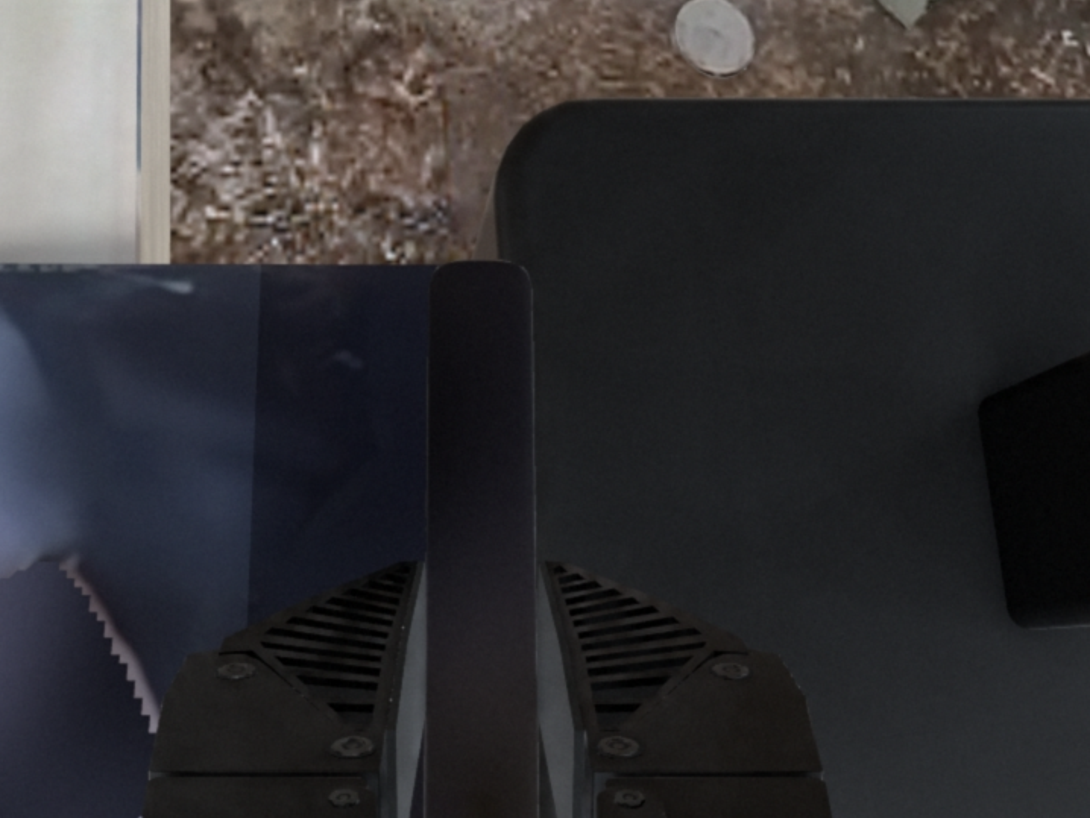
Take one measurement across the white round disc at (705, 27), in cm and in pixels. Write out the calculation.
True size ~ 9.0 cm
Opposite edges: (683, 4), (746, 68)
Size in pixels = sqrt((746 - 683)**2 + (68 - 4)**2) = 90 px
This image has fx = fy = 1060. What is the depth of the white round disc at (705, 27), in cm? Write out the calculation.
Distance from the camera = focal length * true size / size in pixels = 1060 * 9.0 / 90 = 106.0 cm
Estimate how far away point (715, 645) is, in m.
0.144
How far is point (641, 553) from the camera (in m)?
0.632
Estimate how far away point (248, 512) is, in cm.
19.3
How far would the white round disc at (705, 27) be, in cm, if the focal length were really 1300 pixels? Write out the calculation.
Distance from the camera = focal length * true size / size in pixels = 1300 * 9.0 / 90 = 130.0 cm
